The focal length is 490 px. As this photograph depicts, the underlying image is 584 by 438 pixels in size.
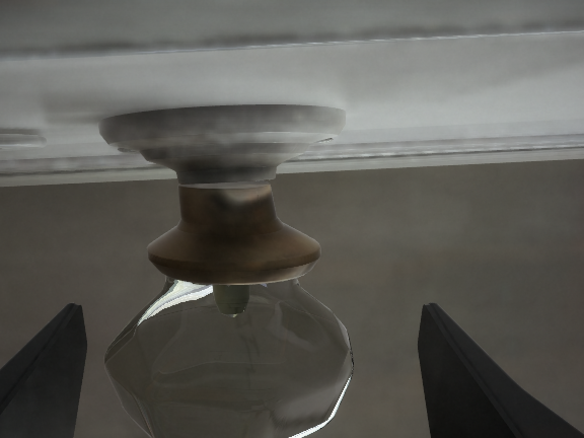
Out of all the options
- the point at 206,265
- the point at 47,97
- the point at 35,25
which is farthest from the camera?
the point at 206,265

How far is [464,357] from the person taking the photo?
0.091 meters

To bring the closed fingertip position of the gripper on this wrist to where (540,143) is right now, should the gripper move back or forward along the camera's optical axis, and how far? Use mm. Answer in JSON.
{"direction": "forward", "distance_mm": 532}

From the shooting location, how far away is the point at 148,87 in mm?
60

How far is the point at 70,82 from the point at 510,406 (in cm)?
7.8

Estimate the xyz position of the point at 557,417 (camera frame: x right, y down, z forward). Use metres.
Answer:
(0.040, 0.030, 0.077)

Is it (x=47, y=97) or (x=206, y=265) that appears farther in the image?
(x=206, y=265)

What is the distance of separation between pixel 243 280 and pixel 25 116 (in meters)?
0.048

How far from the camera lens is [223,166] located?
0.096 m

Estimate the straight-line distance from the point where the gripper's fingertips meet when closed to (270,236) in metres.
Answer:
0.022

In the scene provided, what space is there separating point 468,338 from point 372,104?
0.048 metres

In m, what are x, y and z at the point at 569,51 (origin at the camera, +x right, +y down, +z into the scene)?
(0.028, -0.017, 0.053)

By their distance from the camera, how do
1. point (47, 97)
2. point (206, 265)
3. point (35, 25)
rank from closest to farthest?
point (35, 25) < point (47, 97) < point (206, 265)

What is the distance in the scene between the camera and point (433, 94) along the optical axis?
8.2 centimetres

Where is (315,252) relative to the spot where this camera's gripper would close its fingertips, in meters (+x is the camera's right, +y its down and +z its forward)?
(0.014, -0.017, -0.006)

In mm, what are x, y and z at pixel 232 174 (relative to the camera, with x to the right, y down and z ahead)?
(-12, -9, 98)

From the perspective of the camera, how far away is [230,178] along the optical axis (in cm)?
9.8

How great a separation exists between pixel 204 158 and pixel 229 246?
0.058 ft

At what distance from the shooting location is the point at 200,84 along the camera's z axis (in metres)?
0.060

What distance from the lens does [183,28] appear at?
4.2cm

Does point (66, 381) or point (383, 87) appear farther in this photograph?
point (66, 381)

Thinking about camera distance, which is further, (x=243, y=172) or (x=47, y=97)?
(x=243, y=172)

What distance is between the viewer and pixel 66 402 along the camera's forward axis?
9.5cm

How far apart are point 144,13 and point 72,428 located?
0.090 metres

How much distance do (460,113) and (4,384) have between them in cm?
11.1

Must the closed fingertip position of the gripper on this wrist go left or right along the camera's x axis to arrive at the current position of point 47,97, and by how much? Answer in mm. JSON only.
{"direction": "left", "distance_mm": 24}

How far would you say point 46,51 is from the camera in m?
0.041
